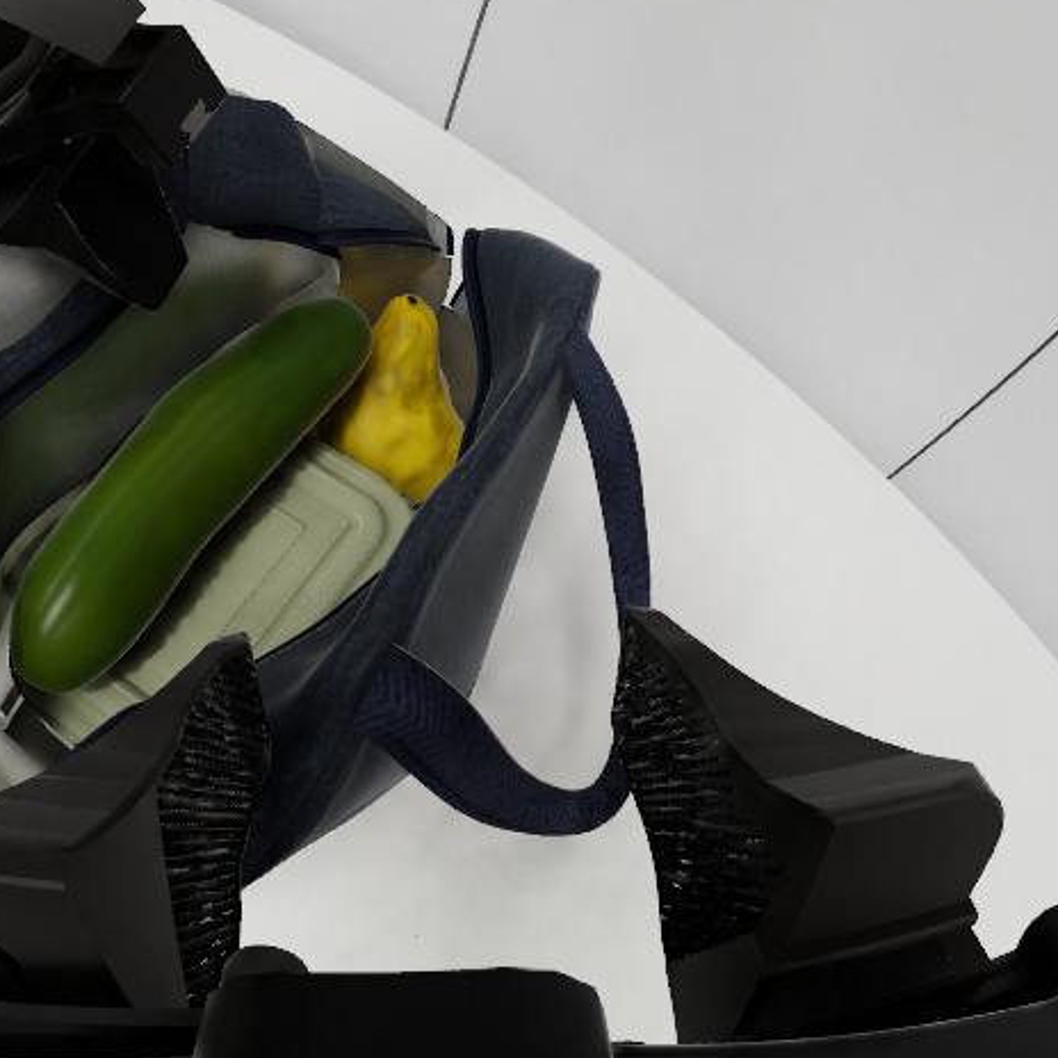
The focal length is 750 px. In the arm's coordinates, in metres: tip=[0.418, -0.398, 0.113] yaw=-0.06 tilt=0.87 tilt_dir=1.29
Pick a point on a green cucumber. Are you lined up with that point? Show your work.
Green cucumber: pixel (106, 607)
Spot straight below the gripper: (415, 701)
Gap right in the picture ≈ -0.075 m
Gap up in the picture ≈ 0.036 m
Picture right, in the arm's axes = (cos(yaw), sin(yaw)) = (cos(-0.06), sin(-0.06)) = (0.998, -0.060)
Picture up, in the arm's axes = (-sin(yaw), cos(yaw)) = (0.060, 0.998)
Move = gap right · picture right + gap up · picture up = -0.075 · (0.998, -0.060) + 0.036 · (0.060, 0.998) = (-0.073, 0.040) m
Goal = tip + move = (0.418, -0.398) + (-0.073, 0.040) = (0.345, -0.358) m
Length of the move = √((-0.073)² + 0.040²) = 0.083 m
Lined up (within 0.02 m)? 0.083 ≥ 0.02, so no
